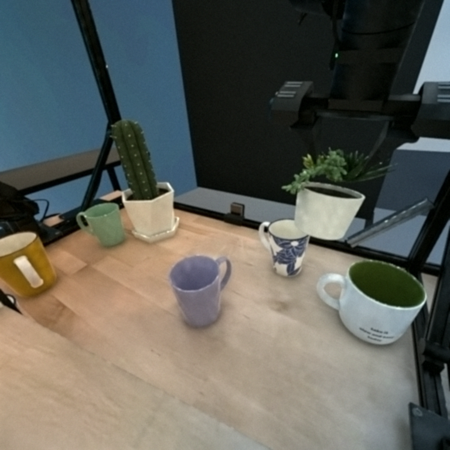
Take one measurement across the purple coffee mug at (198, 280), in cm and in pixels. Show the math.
True size ~ 12.3 cm
Edges: (197, 326), (200, 255)
Apparent size = sqrt((200 - 197)**2 + (326 - 255)**2) = 71 px
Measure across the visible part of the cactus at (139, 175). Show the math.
True size ~ 29.1 cm
Edges: (116, 122), (164, 232)
Apparent size = sqrt((164 - 116)**2 + (232 - 122)**2) = 120 px
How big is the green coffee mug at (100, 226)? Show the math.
True size ~ 12.0 cm
Edges: (95, 205), (106, 247)
Apparent size = sqrt((106 - 95)**2 + (247 - 205)**2) = 43 px
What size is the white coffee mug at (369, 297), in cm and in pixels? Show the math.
True size ~ 12.4 cm
Edges: (344, 323), (399, 267)
Apparent size = sqrt((399 - 344)**2 + (323 - 267)**2) = 78 px
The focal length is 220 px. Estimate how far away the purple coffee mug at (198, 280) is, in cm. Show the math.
Depth = focal length * true size / apparent size = 220 * 12.3 / 71 = 38.1 cm
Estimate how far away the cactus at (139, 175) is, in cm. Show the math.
Depth = focal length * true size / apparent size = 220 * 29.1 / 120 = 53.4 cm
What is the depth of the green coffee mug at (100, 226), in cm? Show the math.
Depth = focal length * true size / apparent size = 220 * 12.0 / 43 = 61.4 cm
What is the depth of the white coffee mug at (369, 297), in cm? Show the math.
Depth = focal length * true size / apparent size = 220 * 12.4 / 78 = 35.0 cm
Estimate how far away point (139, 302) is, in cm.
44.0
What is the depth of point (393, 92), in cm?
150.2
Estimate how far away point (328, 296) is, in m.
0.374
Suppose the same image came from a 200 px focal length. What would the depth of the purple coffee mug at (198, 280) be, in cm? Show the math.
Depth = focal length * true size / apparent size = 200 * 12.3 / 71 = 34.6 cm
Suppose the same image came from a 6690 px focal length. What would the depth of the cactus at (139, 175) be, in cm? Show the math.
Depth = focal length * true size / apparent size = 6690 * 29.1 / 120 = 1622.3 cm
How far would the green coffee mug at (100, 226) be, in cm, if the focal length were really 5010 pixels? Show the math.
Depth = focal length * true size / apparent size = 5010 * 12.0 / 43 = 1398.1 cm
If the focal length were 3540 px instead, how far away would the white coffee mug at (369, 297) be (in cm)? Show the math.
Depth = focal length * true size / apparent size = 3540 * 12.4 / 78 = 562.8 cm
